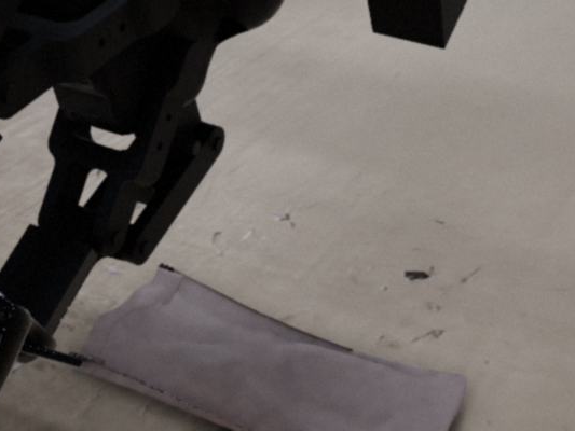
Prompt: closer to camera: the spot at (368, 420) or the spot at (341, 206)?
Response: The spot at (368, 420).

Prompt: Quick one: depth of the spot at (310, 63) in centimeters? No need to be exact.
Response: Around 79 cm.

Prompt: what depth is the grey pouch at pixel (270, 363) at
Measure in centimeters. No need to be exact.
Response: Around 48 cm.

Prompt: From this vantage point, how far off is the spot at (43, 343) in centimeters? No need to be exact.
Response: Around 23 cm.

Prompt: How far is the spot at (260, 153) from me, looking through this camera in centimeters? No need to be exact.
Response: Around 67 cm.

